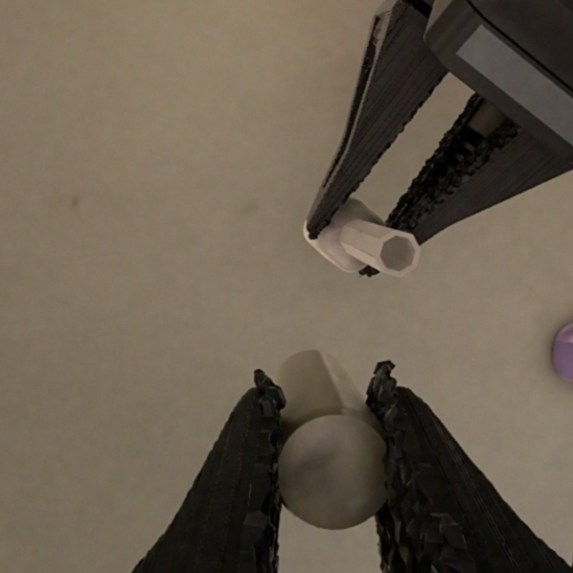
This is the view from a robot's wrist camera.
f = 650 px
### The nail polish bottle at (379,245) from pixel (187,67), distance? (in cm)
About 18.0 centimetres, straight-line.

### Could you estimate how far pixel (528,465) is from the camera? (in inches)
I'd say 14.0 inches.

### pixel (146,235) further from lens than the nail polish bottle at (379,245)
Yes

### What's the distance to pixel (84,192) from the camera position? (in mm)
Estimated at 291 millimetres.

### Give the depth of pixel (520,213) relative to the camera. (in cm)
The camera is 35.3 centimetres from pixel (520,213).

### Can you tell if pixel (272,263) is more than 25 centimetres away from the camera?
Yes

